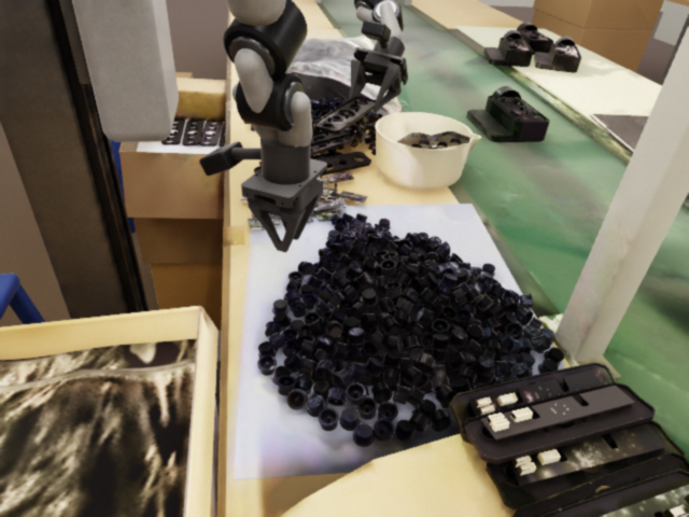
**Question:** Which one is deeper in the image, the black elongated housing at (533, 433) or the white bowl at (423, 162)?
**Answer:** white bowl

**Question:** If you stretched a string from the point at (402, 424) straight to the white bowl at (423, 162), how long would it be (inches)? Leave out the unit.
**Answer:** 20.0

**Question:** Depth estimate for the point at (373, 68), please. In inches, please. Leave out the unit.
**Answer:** 37.5

